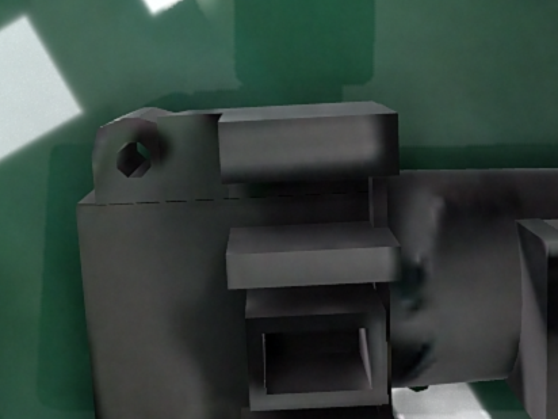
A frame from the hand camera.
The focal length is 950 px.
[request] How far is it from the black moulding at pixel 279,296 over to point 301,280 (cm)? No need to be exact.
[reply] 1 cm
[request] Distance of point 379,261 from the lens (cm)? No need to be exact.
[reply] 10 cm
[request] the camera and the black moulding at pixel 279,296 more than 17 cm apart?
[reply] no
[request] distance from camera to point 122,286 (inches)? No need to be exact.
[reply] 4 in
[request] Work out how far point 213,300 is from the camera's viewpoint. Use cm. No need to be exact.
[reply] 11 cm
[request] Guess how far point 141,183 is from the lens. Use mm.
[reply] 108 mm
